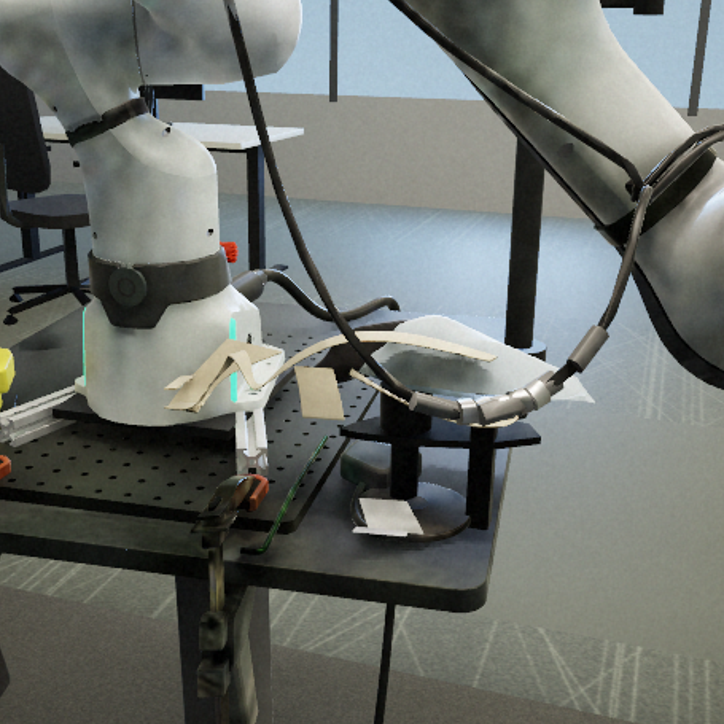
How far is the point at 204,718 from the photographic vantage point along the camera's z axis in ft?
3.628

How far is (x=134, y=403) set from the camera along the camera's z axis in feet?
2.743

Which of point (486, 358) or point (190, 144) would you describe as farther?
point (190, 144)

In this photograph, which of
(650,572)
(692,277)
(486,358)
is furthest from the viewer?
(650,572)

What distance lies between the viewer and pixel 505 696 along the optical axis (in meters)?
1.820

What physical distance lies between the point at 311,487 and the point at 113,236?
0.861ft

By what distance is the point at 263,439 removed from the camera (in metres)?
0.809

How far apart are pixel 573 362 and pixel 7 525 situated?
51.4 centimetres

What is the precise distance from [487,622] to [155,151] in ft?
5.025

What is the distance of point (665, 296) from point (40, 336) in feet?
2.951

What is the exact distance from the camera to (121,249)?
2.632 feet

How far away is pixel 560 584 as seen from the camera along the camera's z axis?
2.210m

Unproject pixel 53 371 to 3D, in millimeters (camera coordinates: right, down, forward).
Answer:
(-339, 10, 1067)

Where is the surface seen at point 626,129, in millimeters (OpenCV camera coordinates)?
(123, -108, 453)

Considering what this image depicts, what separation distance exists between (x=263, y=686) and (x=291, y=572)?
0.502 metres

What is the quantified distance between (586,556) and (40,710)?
4.158 feet

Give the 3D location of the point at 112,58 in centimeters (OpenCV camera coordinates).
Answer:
(-19.3, -23.5, 75.3)

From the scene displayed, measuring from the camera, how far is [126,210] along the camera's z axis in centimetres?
79.0

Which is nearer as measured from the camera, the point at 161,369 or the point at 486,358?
the point at 486,358

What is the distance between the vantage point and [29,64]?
75.5 cm

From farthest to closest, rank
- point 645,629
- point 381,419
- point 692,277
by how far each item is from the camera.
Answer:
point 645,629 → point 381,419 → point 692,277

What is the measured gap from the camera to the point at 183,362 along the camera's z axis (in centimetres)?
83.5

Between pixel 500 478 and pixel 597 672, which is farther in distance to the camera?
pixel 597 672
